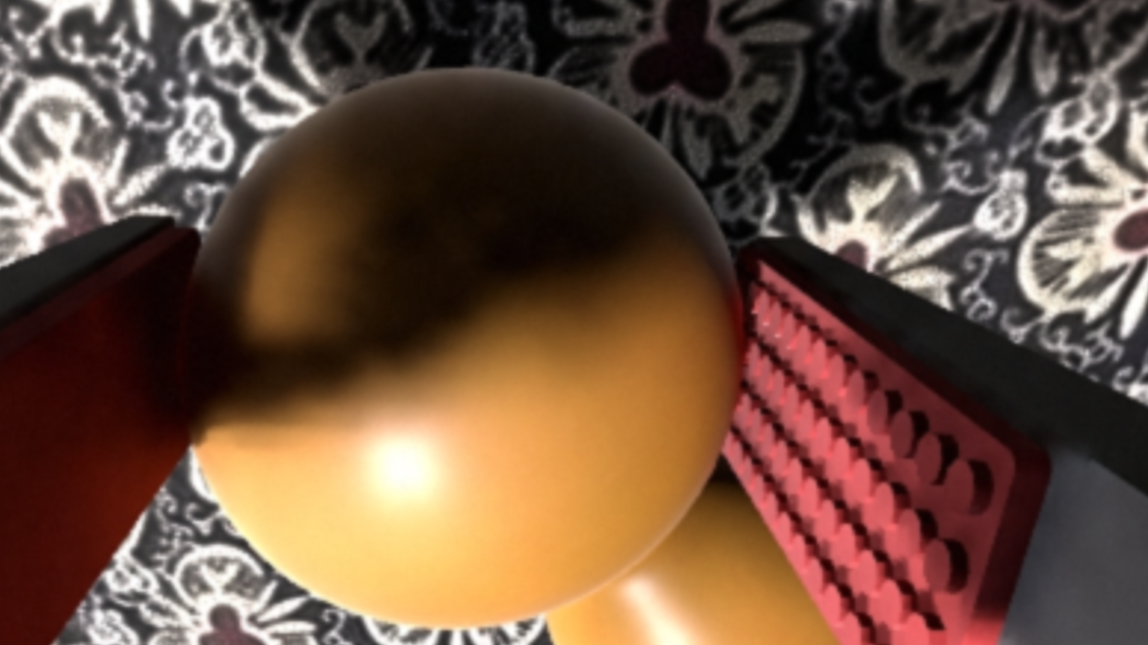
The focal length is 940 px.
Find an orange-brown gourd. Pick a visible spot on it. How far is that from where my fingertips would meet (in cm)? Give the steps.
Where the fingertips would meet: at (460, 326), depth ≈ 10.7 cm
Orange-brown gourd: at (392, 270), depth ≈ 7.2 cm
Forward = object depth − fingertip depth = 7.2 − 10.7 = -3.5 cm
Right of the fingertips ≈ -0.6 cm
Down from the fingertips ≈ 0.1 cm
Total distance = √(forward² + right² + down²) = √((-3.5)² + (-0.6)² + 0.1²) = 3.6 cm
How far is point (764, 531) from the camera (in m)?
0.11
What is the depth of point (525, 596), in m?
0.08
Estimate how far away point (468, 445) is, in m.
0.07
